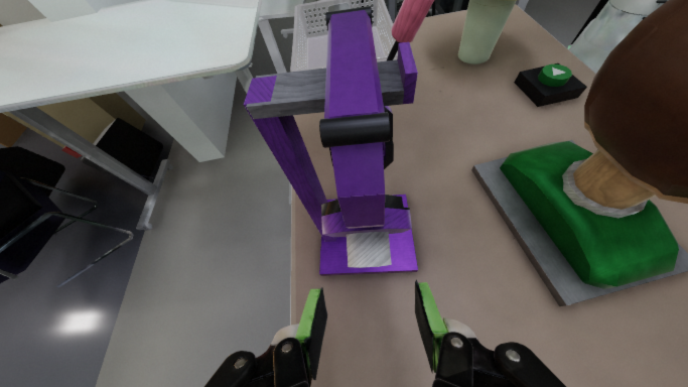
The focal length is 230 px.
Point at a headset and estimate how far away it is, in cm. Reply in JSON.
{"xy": [358, 147], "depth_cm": 9.9}
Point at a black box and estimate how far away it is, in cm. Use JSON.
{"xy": [563, 86], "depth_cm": 41.0}
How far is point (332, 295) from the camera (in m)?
0.299
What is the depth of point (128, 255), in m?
1.360
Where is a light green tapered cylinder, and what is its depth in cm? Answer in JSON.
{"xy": [488, 20], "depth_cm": 43.0}
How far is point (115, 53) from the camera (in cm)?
72.1
